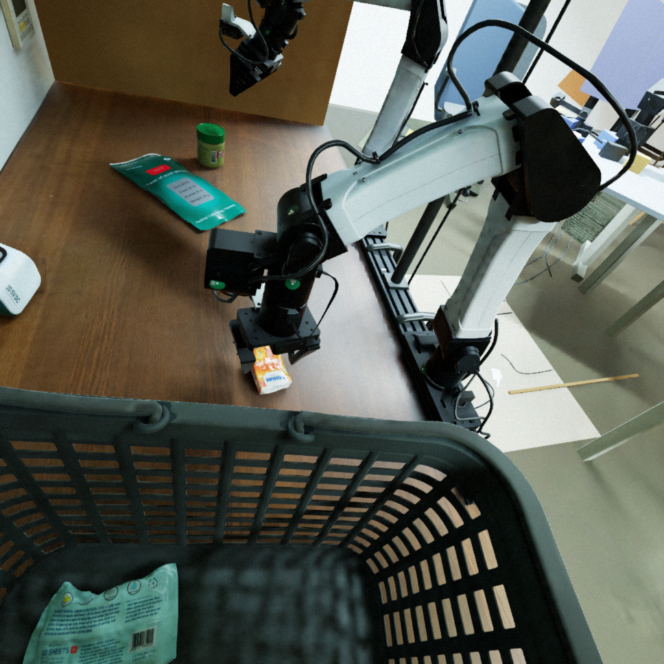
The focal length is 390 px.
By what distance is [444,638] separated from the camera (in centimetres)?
31.3

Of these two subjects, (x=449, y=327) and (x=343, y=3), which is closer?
(x=449, y=327)

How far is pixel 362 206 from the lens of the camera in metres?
0.38

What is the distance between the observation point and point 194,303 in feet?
2.24

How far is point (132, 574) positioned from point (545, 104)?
1.877 feet

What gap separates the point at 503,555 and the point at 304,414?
171mm

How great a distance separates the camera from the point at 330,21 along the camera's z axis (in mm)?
1107

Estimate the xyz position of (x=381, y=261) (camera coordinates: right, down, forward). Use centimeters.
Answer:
(11.1, -15.8, 86.8)

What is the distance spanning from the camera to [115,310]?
0.63 m

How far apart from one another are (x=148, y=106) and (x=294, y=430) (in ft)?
4.03

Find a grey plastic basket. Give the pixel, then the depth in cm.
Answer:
[218, 598], 39.7 cm

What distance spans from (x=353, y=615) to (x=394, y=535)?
4.44 inches

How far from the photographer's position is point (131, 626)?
346 mm

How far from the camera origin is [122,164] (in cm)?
89.7

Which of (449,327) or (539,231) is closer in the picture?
(539,231)

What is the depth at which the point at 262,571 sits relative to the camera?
42.1 centimetres

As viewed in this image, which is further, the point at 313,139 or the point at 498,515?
the point at 313,139

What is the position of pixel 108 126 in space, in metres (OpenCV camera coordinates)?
(-0.574, -0.527, 0.996)
